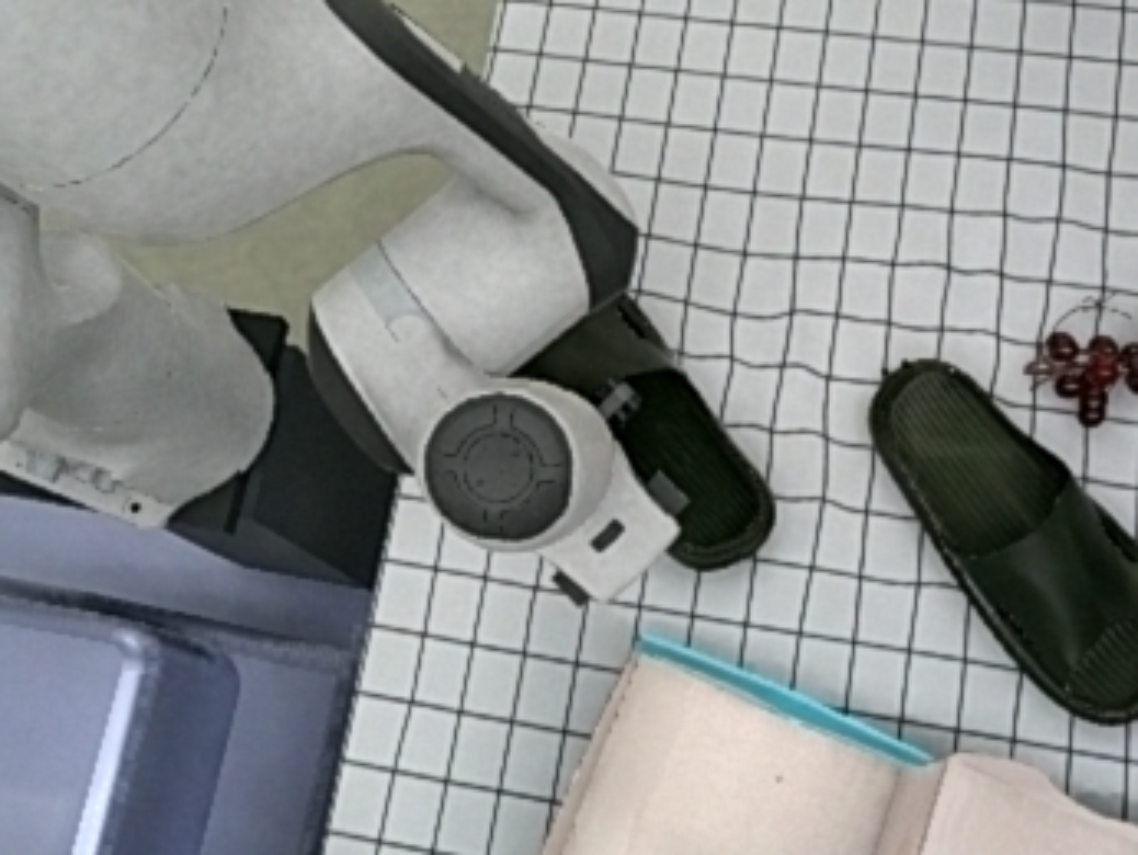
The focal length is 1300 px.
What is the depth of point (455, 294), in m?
0.628
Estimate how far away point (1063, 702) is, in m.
0.876
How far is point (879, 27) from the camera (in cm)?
104.2
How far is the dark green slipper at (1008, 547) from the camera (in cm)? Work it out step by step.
Real size ≈ 10.9 cm
Edges: (960, 591), (1079, 483)
Apparent size = √((1079 − 960)² + (591 − 483)²) = 161 px
Depth = focal length × real size ÷ apparent size = 1300 × 10.9 ÷ 161 = 88.0 cm
